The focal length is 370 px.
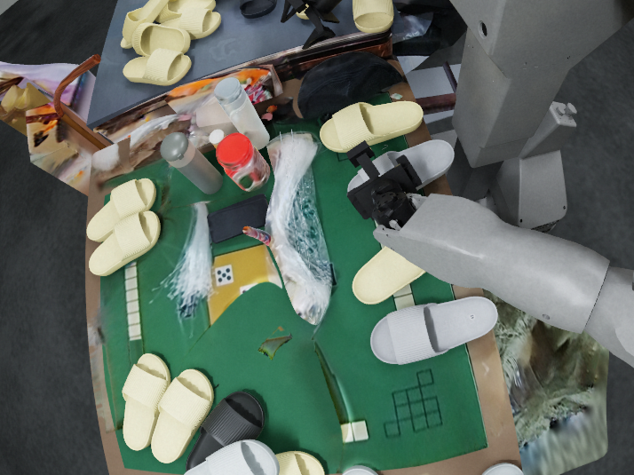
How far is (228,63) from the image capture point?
0.902 meters

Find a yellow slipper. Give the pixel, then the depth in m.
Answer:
(395, 116), 0.849 m

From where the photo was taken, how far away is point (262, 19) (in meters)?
0.933

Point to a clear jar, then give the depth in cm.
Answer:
(256, 173), 83.3 cm

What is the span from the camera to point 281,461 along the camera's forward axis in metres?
0.646

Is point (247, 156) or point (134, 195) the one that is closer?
point (247, 156)

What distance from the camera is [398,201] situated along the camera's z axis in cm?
53.5

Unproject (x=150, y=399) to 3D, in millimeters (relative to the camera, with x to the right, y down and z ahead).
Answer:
(-379, 368, 728)

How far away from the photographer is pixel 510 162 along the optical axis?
42.54 inches

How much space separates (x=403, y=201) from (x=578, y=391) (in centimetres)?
74.9

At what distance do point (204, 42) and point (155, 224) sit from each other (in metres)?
0.550

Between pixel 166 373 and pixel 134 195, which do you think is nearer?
pixel 166 373

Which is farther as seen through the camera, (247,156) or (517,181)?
(517,181)

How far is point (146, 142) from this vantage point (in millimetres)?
949

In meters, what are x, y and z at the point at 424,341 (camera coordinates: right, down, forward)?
(0.198, 0.193, 0.645)

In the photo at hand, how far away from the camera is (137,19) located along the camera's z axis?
101.0 centimetres

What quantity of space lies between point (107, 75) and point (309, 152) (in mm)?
776

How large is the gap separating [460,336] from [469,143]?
19.91 inches

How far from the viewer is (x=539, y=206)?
1068 millimetres
